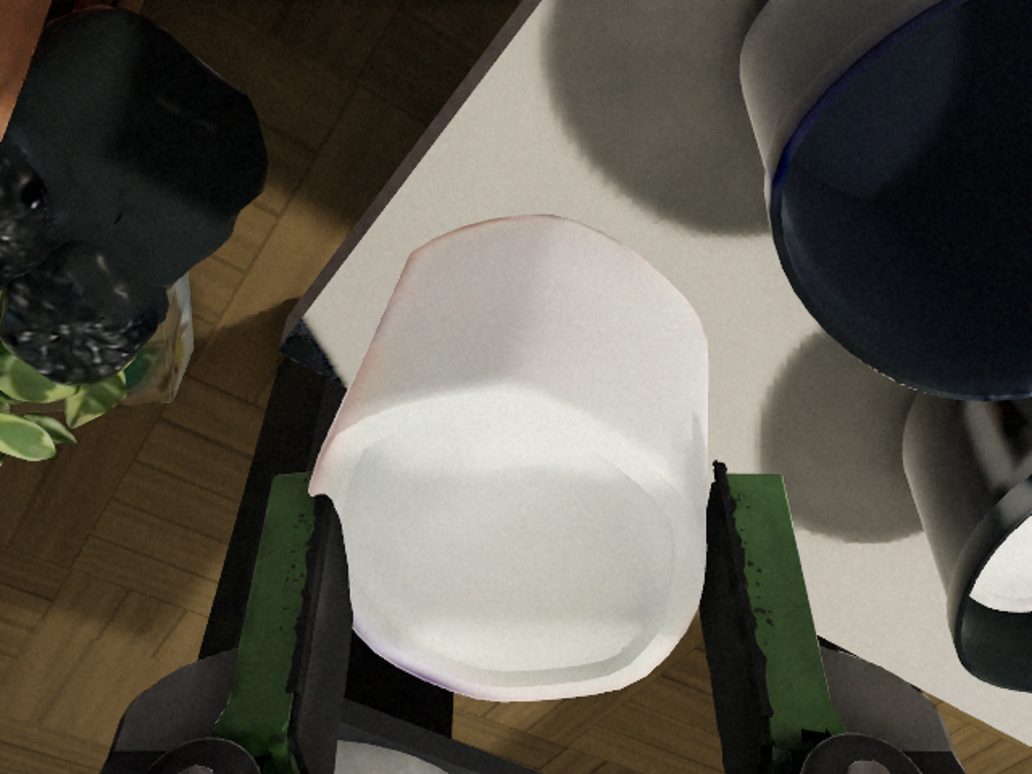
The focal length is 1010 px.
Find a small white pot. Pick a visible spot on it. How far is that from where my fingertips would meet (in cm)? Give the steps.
Where the fingertips would meet: pixel (527, 507), depth ≈ 13.9 cm
Small white pot: pixel (492, 578), depth ≈ 13.9 cm
Ahead = object depth − fingertip depth = 13.9 − 13.9 = 0.0 cm
Right of the fingertips ≈ -0.5 cm
Down from the fingertips ≈ 1.0 cm
Straight-line distance = √(ahead² + right² + down²) = √(0.0² + (-0.5)² + 1.0²) = 1.1 cm
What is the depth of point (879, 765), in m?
0.10
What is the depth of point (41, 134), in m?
0.44
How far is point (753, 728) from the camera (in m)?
0.10
